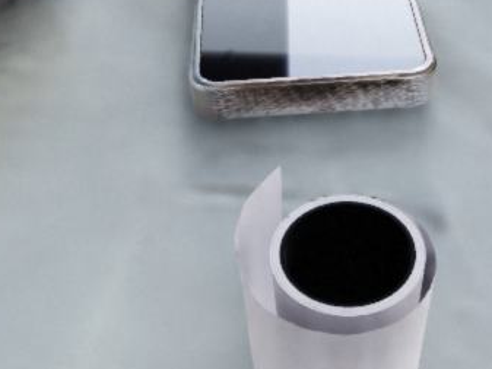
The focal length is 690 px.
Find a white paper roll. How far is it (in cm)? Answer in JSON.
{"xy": [373, 264], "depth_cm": 14.2}
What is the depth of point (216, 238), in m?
0.201
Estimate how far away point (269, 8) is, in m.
0.248
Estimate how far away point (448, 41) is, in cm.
25.5
